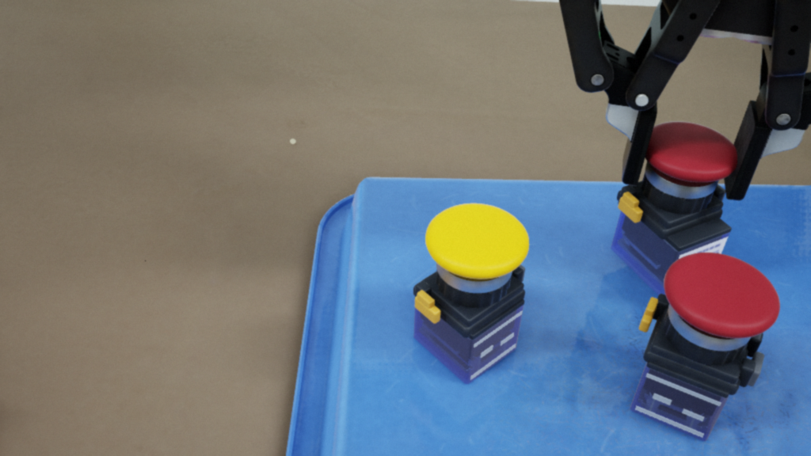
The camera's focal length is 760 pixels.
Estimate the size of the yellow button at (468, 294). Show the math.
Physical size ≈ 7.4 cm
Opposite edges: (454, 375), (485, 204)
Apparent size = √((485 - 454)² + (375 - 204)²) = 174 px
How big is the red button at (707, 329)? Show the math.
Physical size ≈ 7.3 cm
Opposite edges: (667, 425), (737, 259)
Apparent size = √((737 - 667)² + (425 - 259)²) = 180 px
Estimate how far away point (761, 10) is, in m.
0.268
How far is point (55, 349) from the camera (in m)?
0.374
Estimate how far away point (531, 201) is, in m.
0.410
